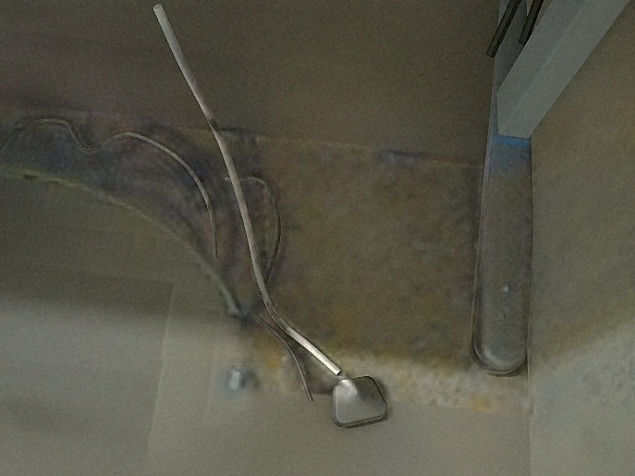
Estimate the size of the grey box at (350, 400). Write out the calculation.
Actual size ≈ 6.5 cm
Edge pixels: (332, 405), (382, 394)
Apparent size = √((382 − 332)² + (405 − 394)²) = 51 px
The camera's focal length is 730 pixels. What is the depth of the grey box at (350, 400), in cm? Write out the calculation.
Depth = focal length × actual size ÷ apparent size = 730 × 6.5 ÷ 51 = 93.0 cm
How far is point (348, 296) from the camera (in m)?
1.00
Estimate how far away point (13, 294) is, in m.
0.95
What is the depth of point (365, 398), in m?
0.92
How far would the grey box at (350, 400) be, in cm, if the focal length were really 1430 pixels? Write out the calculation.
Depth = focal length × actual size ÷ apparent size = 1430 × 6.5 ÷ 51 = 182.3 cm
